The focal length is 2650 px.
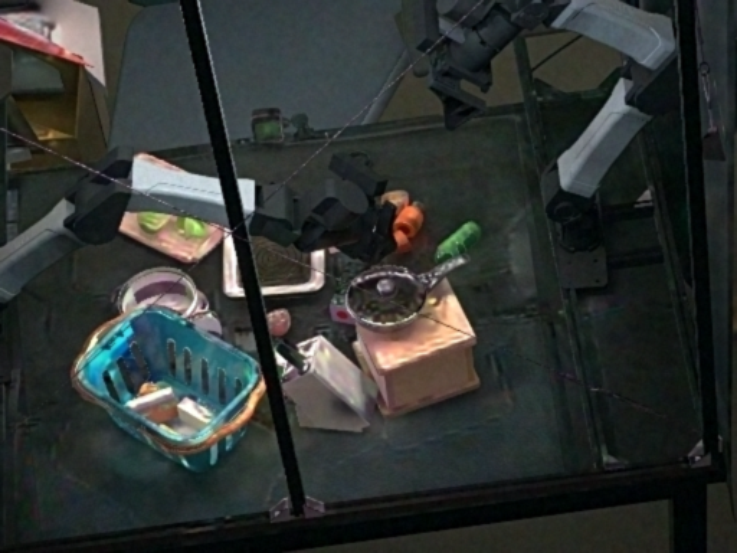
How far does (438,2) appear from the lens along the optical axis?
3.64 m

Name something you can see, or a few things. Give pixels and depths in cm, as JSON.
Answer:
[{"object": "orange carrot", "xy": [410, 225], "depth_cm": 404.9}, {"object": "teal basket", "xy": [174, 327], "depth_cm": 386.3}, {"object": "frying pan", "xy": [459, 261], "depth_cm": 385.4}, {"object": "pan lid", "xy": [383, 278], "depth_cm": 380.3}]

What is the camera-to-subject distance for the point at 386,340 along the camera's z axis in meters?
3.81

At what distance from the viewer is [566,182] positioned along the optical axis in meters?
3.88

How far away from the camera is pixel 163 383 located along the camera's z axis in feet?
12.93

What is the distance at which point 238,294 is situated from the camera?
399.5cm

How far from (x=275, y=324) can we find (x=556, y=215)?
448mm

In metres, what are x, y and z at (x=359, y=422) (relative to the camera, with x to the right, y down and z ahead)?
(-0.014, 0.211, 3.826)

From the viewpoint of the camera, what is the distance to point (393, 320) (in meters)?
3.77

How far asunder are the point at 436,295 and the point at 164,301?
0.45 meters

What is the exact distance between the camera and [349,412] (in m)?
3.81

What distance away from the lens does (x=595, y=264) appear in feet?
13.06

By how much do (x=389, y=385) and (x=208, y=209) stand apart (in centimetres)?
36.4

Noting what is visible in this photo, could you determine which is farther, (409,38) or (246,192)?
(409,38)

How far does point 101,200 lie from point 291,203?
0.28 m

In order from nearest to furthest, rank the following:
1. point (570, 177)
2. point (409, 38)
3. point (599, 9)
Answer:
1. point (599, 9)
2. point (570, 177)
3. point (409, 38)

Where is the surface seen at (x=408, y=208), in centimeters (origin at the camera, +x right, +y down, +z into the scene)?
(6.1, -10.5, 406.6)

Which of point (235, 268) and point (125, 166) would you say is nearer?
point (125, 166)
